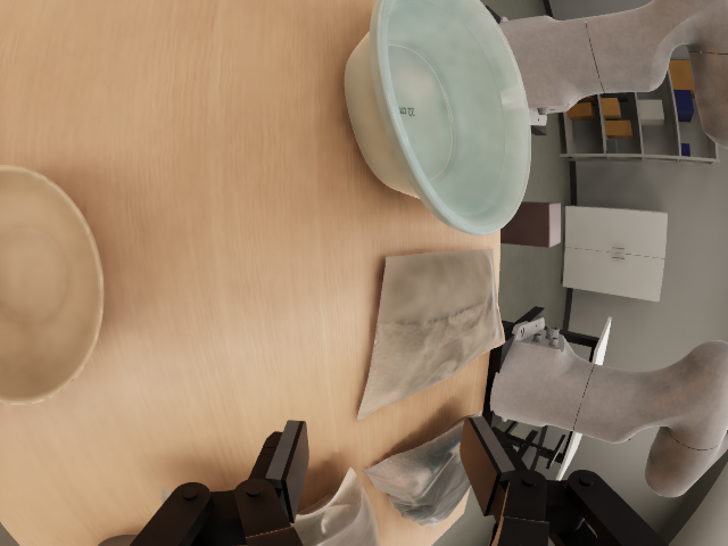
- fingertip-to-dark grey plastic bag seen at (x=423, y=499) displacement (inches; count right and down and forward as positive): (3, 10, 7)
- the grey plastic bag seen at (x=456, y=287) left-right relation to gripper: right
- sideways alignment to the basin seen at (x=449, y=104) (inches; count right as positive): 3
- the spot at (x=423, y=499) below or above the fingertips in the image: below
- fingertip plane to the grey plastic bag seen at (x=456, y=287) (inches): 8
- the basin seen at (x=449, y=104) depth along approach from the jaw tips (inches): 9
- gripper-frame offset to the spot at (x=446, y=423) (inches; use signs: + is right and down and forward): (4, 7, 10)
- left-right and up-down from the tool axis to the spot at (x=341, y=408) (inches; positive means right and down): (-1, 3)
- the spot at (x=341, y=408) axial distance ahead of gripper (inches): 6
